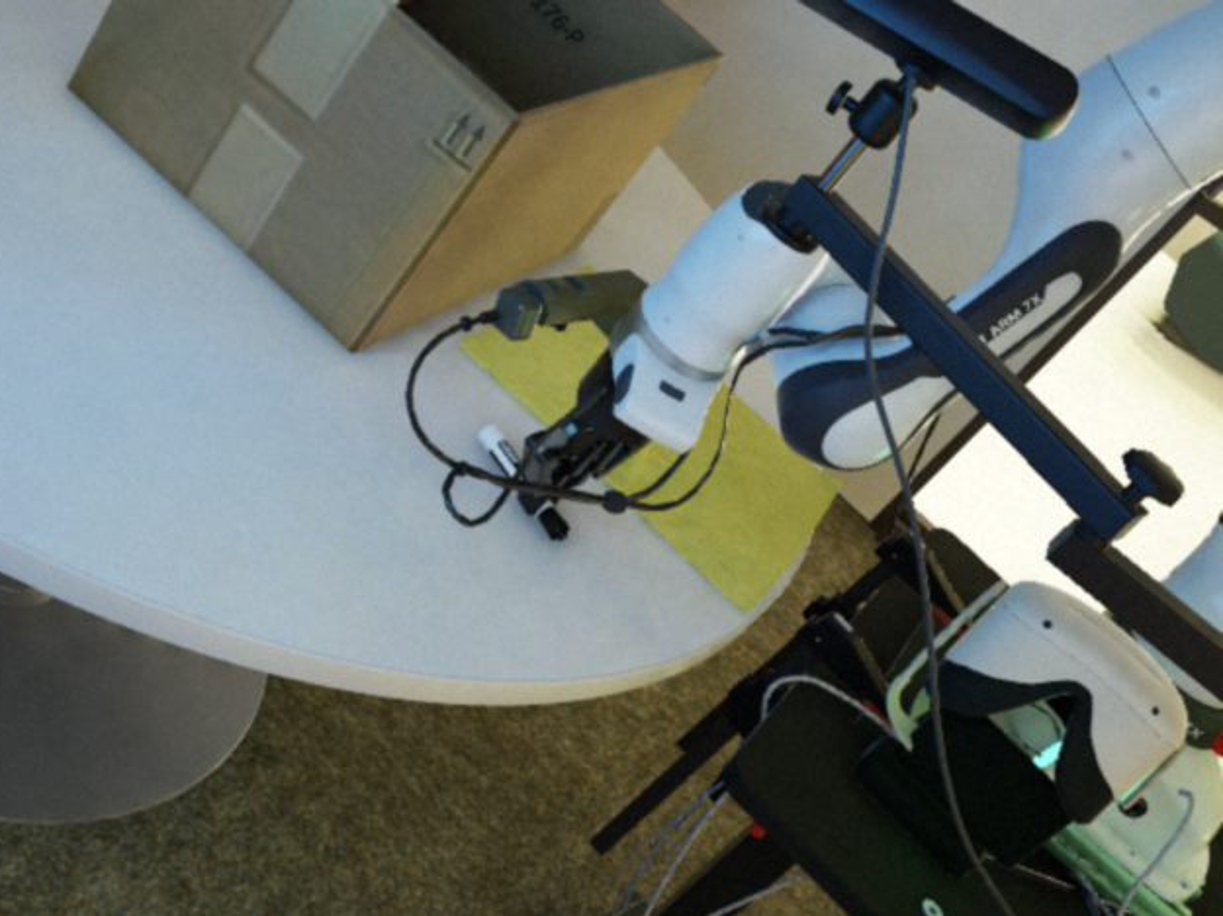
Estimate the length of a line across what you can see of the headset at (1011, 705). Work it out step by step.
True span ≈ 16.1 cm
Opposite edges: (952, 646), (1110, 804)
Span in pixels = √((1110 - 952)² + (804 - 646)²) = 223 px
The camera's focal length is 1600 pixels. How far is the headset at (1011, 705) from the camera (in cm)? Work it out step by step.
Distance from the camera = focal length × true span / span in pixels = 1600 × 16.1 / 223 = 115.5 cm
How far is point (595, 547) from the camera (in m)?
1.361
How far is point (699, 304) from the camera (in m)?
1.141
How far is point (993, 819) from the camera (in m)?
1.247
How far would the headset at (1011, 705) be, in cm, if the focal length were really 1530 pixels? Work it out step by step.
Distance from the camera = focal length × true span / span in pixels = 1530 × 16.1 / 223 = 110.5 cm
